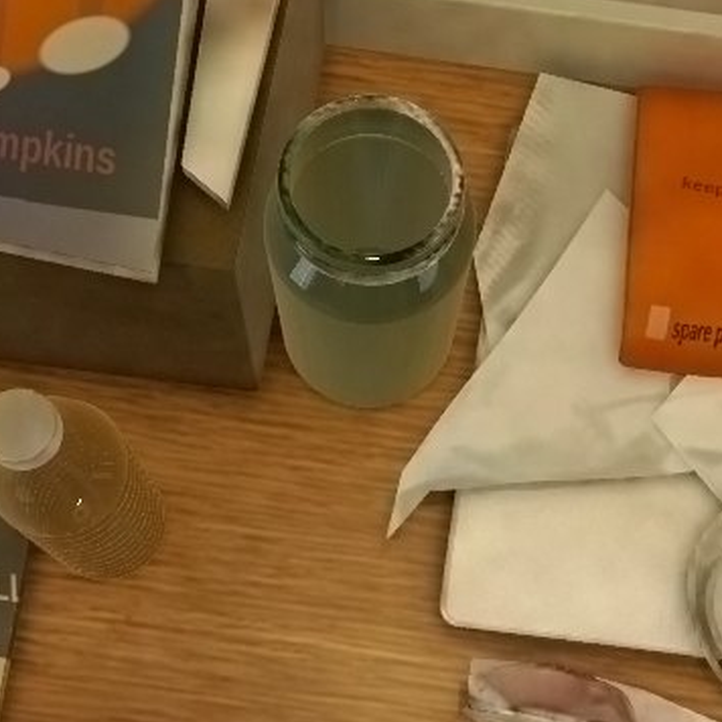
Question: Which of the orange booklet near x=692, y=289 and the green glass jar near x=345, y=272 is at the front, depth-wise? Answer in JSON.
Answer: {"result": "green glass jar"}

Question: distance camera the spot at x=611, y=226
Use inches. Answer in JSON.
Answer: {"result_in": 25.5}

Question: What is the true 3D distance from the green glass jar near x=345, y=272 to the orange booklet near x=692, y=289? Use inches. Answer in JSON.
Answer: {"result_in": 8.9}

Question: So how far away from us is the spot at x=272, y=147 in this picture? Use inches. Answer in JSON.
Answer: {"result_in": 21.6}

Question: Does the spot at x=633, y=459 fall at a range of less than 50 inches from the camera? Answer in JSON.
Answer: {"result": true}

